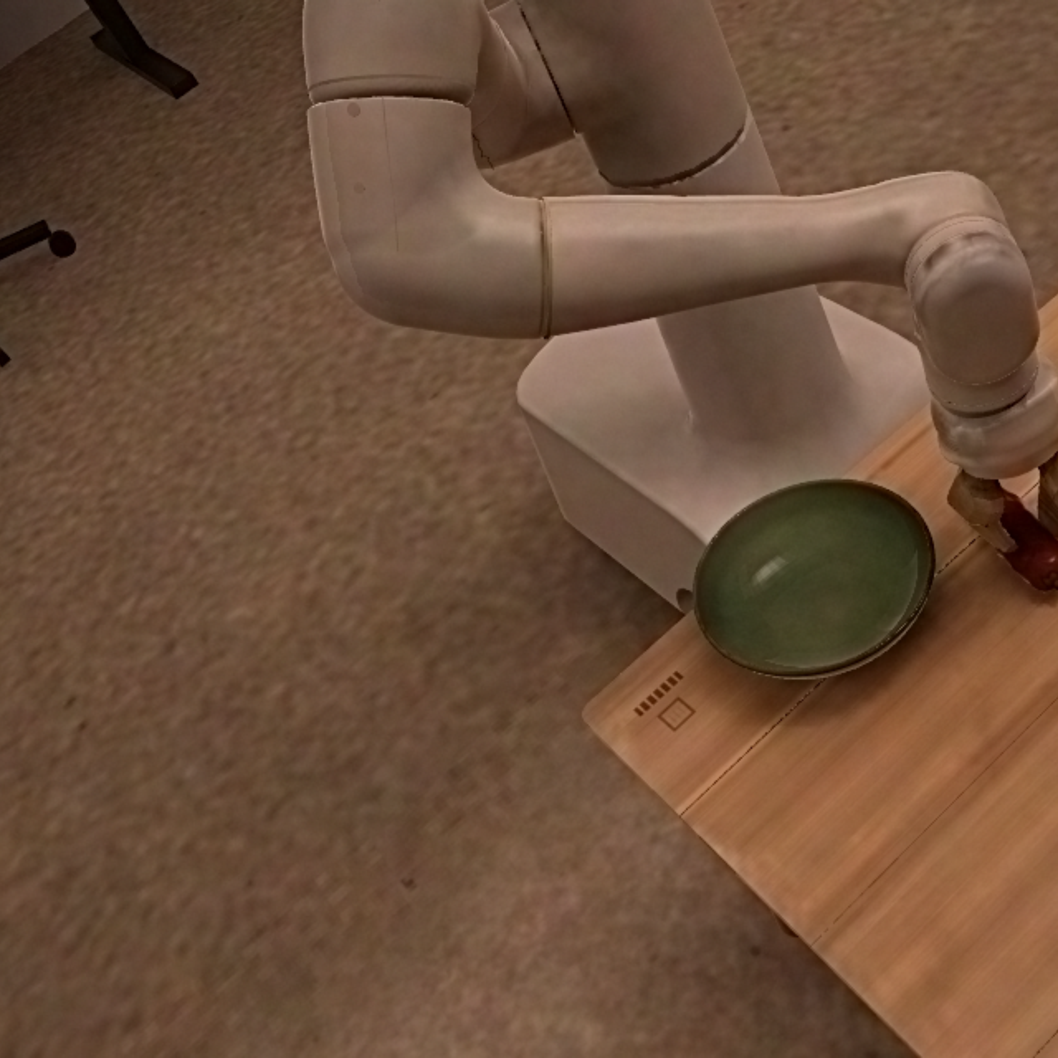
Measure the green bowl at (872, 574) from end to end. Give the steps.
Physical size ≈ 20.2 cm
Opposite edges: (694, 579), (934, 579)
Size in the image = 934 - 694 = 240 px
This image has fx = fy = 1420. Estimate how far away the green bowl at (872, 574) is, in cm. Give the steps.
Distance = focal length · physical size / size in the image = 1420 · 20.2 / 240 = 119.5 cm
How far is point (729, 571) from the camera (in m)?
1.21
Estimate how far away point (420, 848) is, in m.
1.76
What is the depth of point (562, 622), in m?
1.92
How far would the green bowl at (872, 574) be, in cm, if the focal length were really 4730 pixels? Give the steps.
Distance = focal length · physical size / size in the image = 4730 · 20.2 / 240 = 398.1 cm
